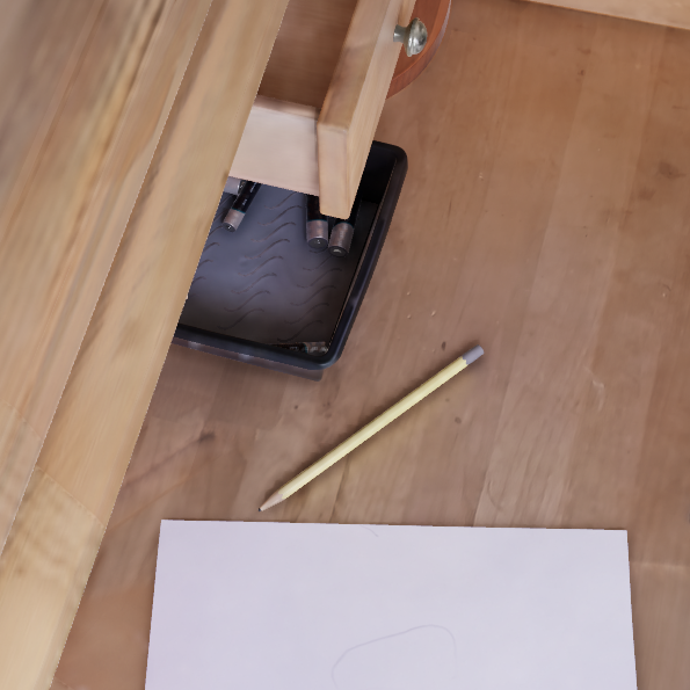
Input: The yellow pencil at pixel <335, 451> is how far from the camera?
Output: 38.1 inches.
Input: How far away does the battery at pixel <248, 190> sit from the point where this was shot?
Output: 41.6 inches.
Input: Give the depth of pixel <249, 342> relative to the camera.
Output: 37.6 inches.
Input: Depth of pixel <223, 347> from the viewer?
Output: 37.8 inches.
